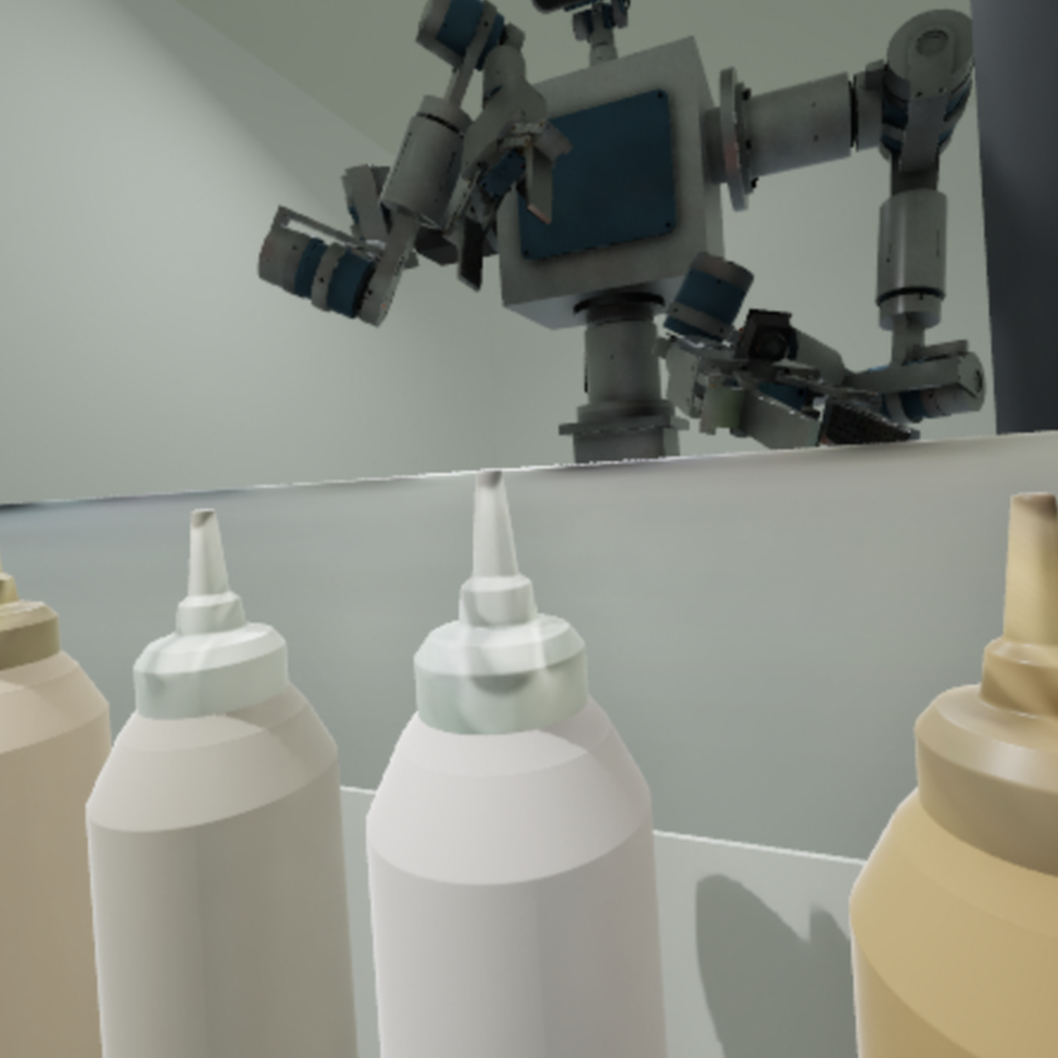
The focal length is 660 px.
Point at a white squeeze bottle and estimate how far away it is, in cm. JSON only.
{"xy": [495, 821], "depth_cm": 10.9}
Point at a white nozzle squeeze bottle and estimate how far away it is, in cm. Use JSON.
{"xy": [222, 892], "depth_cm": 14.2}
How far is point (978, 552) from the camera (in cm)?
13.7
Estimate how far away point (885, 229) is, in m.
0.793
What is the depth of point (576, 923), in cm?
10.8
